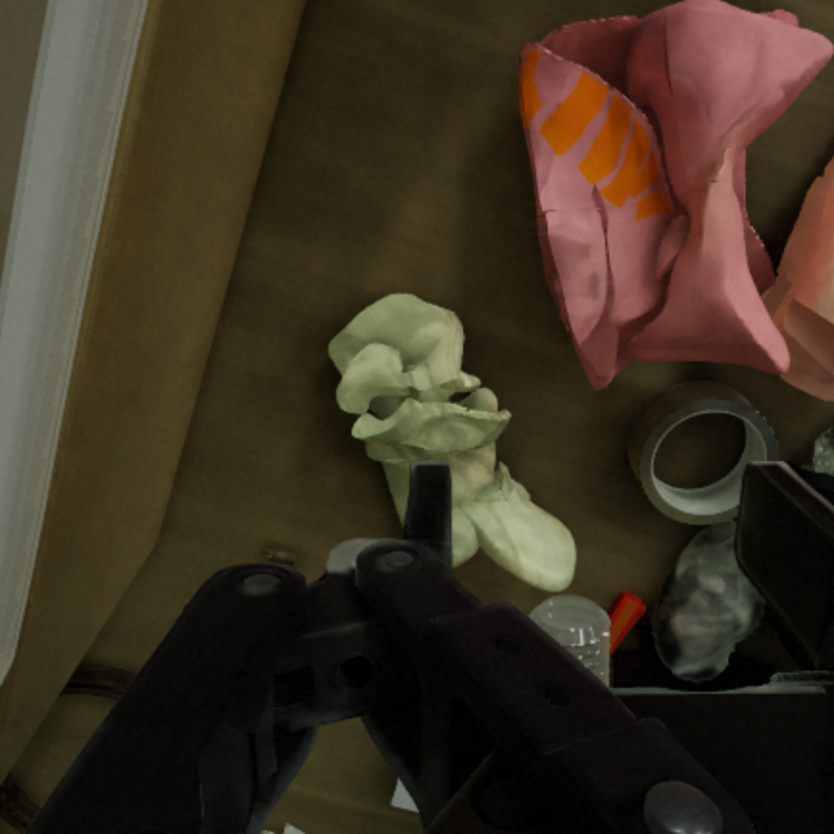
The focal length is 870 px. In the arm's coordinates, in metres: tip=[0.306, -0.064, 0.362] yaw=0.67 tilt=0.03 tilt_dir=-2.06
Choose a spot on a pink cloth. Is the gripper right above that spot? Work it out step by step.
Pink cloth: at (598, 116)
Spot straight below the gripper: (489, 210)
Error right in the image ≈ 0.056 m
Error up in the image ≈ 0.061 m
Image right, in the arm's axes = (cos(yaw), sin(yaw)) = (cos(0.67), sin(0.67)) = (0.784, 0.621)
Image up, in the arm's axes = (-sin(yaw), cos(yaw)) = (-0.621, 0.784)
Move = error right · image right + error up · image up = 0.056 · (0.784, 0.621) + 0.061 · (-0.621, 0.784) = (0.006, 0.083) m
New position = tip + move = (0.306, -0.064) + (0.006, 0.083) = (0.312, 0.019) m
Distance to move = √(0.006² + 0.083²) = 0.083 m
Lined up (within 0.02 m)? 0.083 ≥ 0.02, so no
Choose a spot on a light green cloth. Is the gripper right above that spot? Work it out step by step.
Light green cloth: at (396, 360)
Spot straight below the gripper: (489, 210)
Error right in the image ≈ -0.059 m
Error up in the image ≈ -0.087 m
Image right, in the arm's axes = (cos(yaw), sin(yaw)) = (cos(0.67), sin(0.67)) = (0.784, 0.621)
Image up, in the arm's axes = (-sin(yaw), cos(yaw)) = (-0.621, 0.784)
Move = error right · image right + error up · image up = -0.059 · (0.784, 0.621) + (-0.087) · (-0.621, 0.784) = (0.008, -0.105) m
New position = tip + move = (0.306, -0.064) + (0.008, -0.105) = (0.314, -0.169) m
Distance to move = √(0.008² + (-0.105)²) = 0.105 m
Lined up (within 0.02 m)? 0.105 ≥ 0.02, so no
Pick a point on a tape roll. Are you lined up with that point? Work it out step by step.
Tape roll: at (685, 398)
Spot straight below the gripper: (489, 210)
Error right in the image ≈ 0.133 m
Error up in the image ≈ -0.120 m
Image right, in the arm's axes = (cos(yaw), sin(yaw)) = (cos(0.67), sin(0.67)) = (0.784, 0.621)
Image up, in the arm's axes = (-sin(yaw), cos(yaw)) = (-0.621, 0.784)
Move = error right · image right + error up · image up = 0.133 · (0.784, 0.621) + (-0.120) · (-0.621, 0.784) = (0.179, -0.011) m
New position = tip + move = (0.306, -0.064) + (0.179, -0.011) = (0.485, -0.075) m
Distance to move = √(0.179² + (-0.011)²) = 0.179 m
Lined up (within 0.02 m)? 0.179 ≥ 0.02, so no
